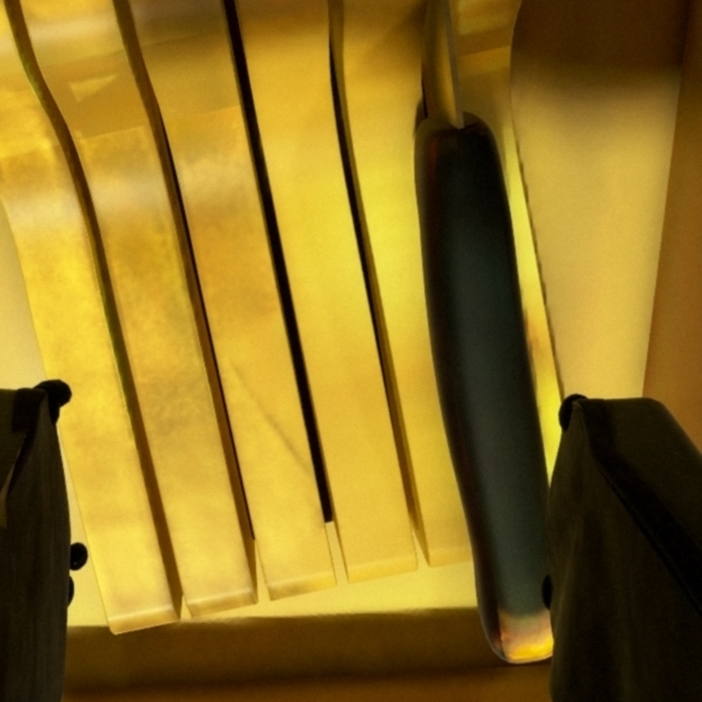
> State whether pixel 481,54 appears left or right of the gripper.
Right.
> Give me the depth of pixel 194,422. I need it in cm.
Roughly 27.4 cm from the viewpoint.
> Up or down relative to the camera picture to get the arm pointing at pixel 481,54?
Up, toward pixel 481,54.
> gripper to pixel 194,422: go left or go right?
Left.
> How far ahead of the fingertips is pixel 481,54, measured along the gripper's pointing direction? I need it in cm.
18.9 cm.
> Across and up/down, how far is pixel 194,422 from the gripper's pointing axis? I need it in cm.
It's 2.3 cm left and 7.1 cm down in the gripper's frame.
